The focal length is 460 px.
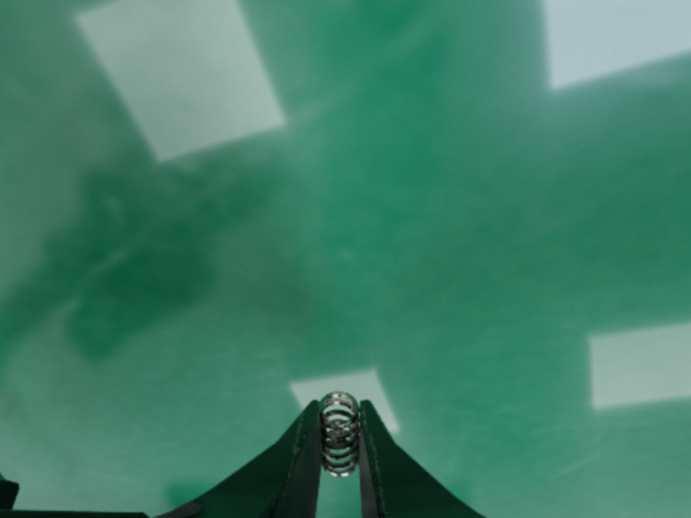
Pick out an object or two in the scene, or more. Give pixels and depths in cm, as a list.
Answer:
- silver coil spring (340,425): 12.8 cm

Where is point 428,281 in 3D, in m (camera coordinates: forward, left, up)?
(0.168, -0.030, -0.008)

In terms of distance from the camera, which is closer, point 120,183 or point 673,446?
point 120,183

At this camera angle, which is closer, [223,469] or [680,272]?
[680,272]

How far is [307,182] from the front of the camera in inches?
5.88

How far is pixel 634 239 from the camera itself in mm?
151

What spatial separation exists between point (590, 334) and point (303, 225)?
4.62 inches

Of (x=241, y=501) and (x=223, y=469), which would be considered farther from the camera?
(x=223, y=469)

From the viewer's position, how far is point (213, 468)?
25.5 cm

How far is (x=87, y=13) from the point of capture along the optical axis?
0.413ft

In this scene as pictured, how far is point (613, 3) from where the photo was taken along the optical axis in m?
0.114

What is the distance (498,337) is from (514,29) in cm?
11.1

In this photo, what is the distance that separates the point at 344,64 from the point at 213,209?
66 mm

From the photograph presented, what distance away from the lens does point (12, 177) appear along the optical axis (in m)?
0.158

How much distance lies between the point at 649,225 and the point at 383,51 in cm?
10.1

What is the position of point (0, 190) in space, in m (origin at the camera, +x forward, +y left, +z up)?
(0.162, 0.122, 0.024)

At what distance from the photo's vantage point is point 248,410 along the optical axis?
0.222 m

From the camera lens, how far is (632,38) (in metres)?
0.118
